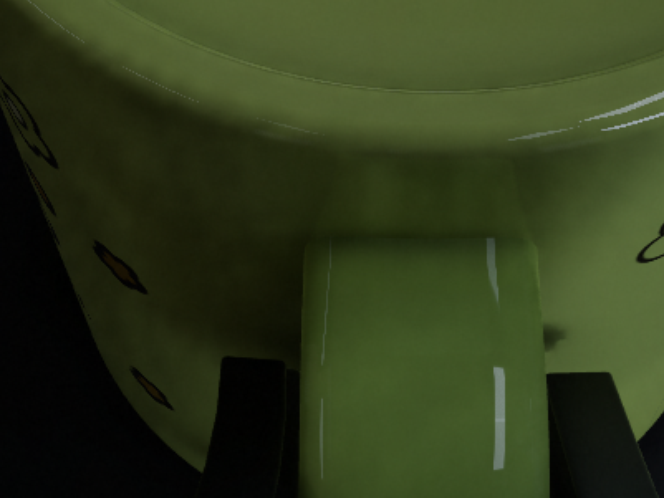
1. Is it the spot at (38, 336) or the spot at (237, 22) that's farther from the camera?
the spot at (38, 336)
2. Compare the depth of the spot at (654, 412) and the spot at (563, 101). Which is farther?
the spot at (654, 412)
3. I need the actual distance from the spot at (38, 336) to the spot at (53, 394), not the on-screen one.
0.8 cm
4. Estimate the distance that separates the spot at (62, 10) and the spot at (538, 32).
3.2 cm
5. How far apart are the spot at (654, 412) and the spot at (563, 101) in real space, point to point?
8.8 cm
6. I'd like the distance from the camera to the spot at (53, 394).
18.8 cm
